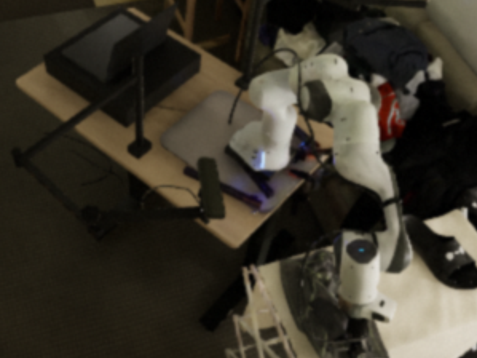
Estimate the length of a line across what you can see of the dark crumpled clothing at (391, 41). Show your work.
Actual size ~ 26.4 cm
Edges: (369, 67), (405, 27)
Apparent size = sqrt((405 - 369)**2 + (67 - 27)**2) = 54 px
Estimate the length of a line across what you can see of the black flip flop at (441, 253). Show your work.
Actual size ~ 28.3 cm
Edges: (408, 214), (471, 288)
Apparent size = sqrt((471 - 408)**2 + (288 - 214)**2) = 97 px
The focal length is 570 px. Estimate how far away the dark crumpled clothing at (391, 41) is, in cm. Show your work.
Depth = focal length * actual size / apparent size = 570 * 26.4 / 54 = 278.7 cm
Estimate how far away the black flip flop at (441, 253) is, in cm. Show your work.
Depth = focal length * actual size / apparent size = 570 * 28.3 / 97 = 166.3 cm
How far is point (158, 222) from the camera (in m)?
2.970
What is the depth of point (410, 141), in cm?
260.2
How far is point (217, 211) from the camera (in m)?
1.315
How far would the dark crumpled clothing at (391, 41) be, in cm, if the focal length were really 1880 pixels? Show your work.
Depth = focal length * actual size / apparent size = 1880 * 26.4 / 54 = 919.1 cm
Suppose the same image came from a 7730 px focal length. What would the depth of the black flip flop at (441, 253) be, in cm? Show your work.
Depth = focal length * actual size / apparent size = 7730 * 28.3 / 97 = 2255.2 cm
